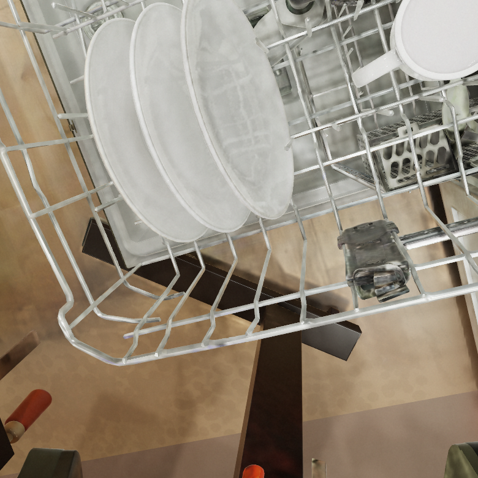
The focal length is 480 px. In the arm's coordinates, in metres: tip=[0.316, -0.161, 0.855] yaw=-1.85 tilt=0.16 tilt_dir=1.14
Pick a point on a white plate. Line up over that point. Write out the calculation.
White plate: at (231, 111)
Where the gripper would land: (300, 136)
Offset right in the picture ≈ -0.055 m
Offset up in the picture ≈ 0.053 m
Picture right, in the arm's axes = (cos(yaw), sin(yaw)) = (cos(-1.85), sin(-1.85)) = (-0.276, -0.961)
Picture up, in the arm's axes = (-sin(yaw), cos(yaw)) = (0.961, -0.276)
Move = offset right × picture right + offset up × picture up = -0.055 × (-0.276, -0.961) + 0.053 × (0.961, -0.276) = (0.066, 0.038) m
New position = tip + move = (0.316, -0.161) + (0.066, 0.038) = (0.382, -0.123) m
Distance to move = √(0.066² + 0.038²) = 0.076 m
Lined up before the move (within 0.02 m)? 0.076 ≥ 0.02, so no
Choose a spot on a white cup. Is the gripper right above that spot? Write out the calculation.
White cup: at (462, 2)
Where the gripper would land: (300, 136)
Offset right in the picture ≈ 0.119 m
Offset up in the picture ≈ 0.133 m
Picture right, in the arm's axes = (cos(yaw), sin(yaw)) = (cos(-1.85), sin(-1.85)) = (-0.276, -0.961)
Picture up, in the arm's axes = (-sin(yaw), cos(yaw)) = (0.961, -0.276)
Move = offset right × picture right + offset up × picture up = 0.119 × (-0.276, -0.961) + 0.133 × (0.961, -0.276) = (0.095, -0.151) m
New position = tip + move = (0.316, -0.161) + (0.095, -0.151) = (0.411, -0.312) m
Distance to move = √(0.095² + (-0.151)²) = 0.178 m
Lined up (within 0.02 m)? 0.178 ≥ 0.02, so no
